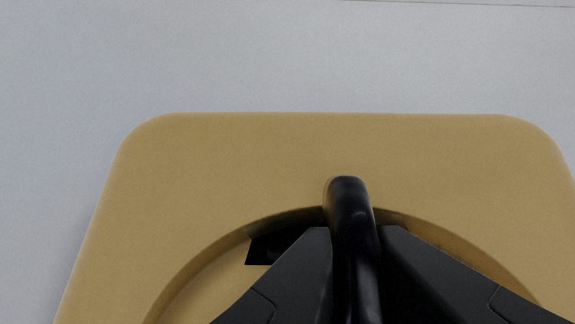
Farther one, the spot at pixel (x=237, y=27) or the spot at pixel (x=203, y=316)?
spot at pixel (x=237, y=27)
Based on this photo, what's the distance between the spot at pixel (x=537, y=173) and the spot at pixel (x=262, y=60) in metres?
0.195
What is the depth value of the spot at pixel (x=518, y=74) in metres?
0.332
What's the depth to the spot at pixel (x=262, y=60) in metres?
0.331
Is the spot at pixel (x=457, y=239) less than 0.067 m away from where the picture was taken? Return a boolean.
false
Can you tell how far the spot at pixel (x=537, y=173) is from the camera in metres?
0.177
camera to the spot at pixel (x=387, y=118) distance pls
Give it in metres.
0.197
